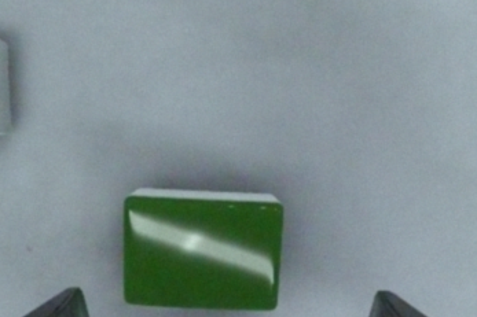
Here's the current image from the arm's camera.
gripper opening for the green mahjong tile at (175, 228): 5.1 cm
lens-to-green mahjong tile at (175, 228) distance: 13.7 cm
